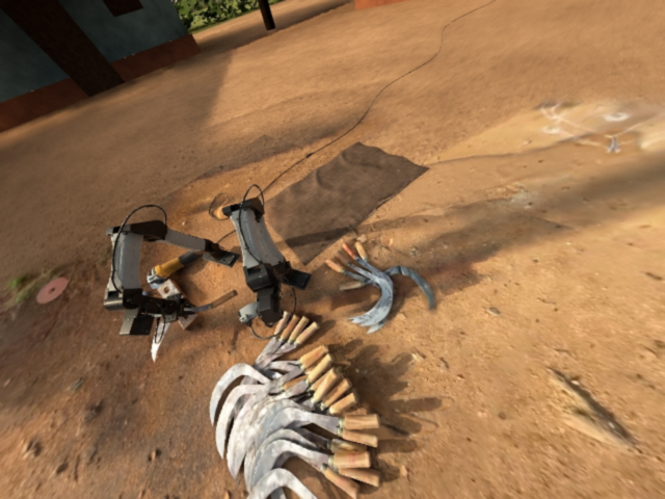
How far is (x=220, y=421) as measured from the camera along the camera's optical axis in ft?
2.279

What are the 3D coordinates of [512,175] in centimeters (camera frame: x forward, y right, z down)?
(106.2, 97.1, -40.0)

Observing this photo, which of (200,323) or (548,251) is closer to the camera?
(548,251)

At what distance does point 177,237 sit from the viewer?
2.625ft

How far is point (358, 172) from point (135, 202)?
1.812 meters

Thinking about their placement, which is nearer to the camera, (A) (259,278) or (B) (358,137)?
(A) (259,278)

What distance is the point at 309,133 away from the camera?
1.782m

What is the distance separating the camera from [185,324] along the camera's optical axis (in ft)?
2.982

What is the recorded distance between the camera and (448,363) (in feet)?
2.172

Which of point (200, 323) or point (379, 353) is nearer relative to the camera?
point (379, 353)

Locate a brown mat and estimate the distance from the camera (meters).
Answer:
(349, 204), 1.169 meters

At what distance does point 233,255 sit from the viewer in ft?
3.442

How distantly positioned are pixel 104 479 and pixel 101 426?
0.177m

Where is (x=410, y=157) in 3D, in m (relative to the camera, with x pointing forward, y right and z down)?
(1.315, 0.524, -0.614)

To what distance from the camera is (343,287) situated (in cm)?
85.4

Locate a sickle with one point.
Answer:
(308, 332)

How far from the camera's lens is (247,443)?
0.628m

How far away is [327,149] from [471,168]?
3.292 feet

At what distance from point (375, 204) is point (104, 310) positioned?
1583 mm
